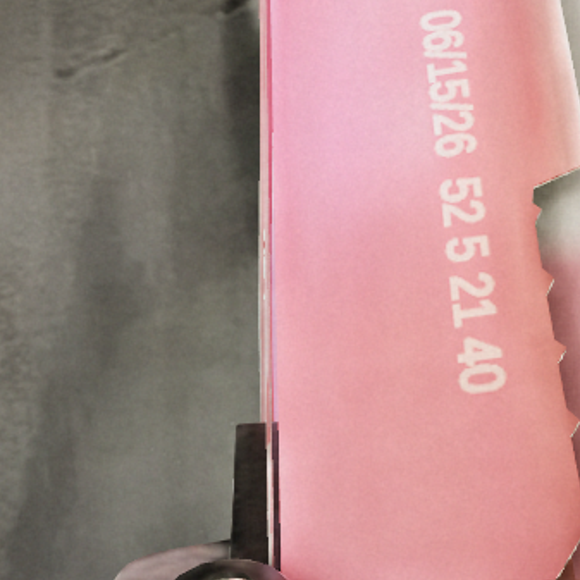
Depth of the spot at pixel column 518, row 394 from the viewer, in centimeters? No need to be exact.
That's 13 cm.
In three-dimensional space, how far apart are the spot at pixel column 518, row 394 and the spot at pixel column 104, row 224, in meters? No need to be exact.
Approximately 0.29 m.
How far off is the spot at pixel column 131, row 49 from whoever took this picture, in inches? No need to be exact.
Approximately 18 in.
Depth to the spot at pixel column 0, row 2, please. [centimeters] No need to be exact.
Approximately 46 cm.
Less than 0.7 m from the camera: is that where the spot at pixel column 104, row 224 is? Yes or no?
Yes.
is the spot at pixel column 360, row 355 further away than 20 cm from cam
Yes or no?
No.
